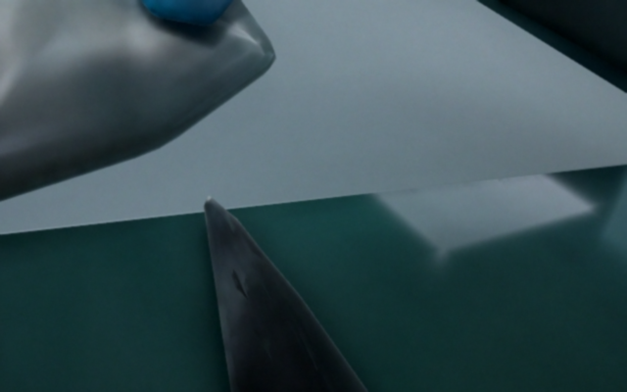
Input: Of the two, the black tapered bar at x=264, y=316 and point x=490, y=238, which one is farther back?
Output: Point x=490, y=238 is deeper.
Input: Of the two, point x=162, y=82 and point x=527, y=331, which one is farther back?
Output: Point x=162, y=82 is deeper.
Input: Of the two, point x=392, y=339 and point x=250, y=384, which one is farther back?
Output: Point x=392, y=339 is deeper.
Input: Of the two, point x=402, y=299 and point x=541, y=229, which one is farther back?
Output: Point x=541, y=229 is deeper.
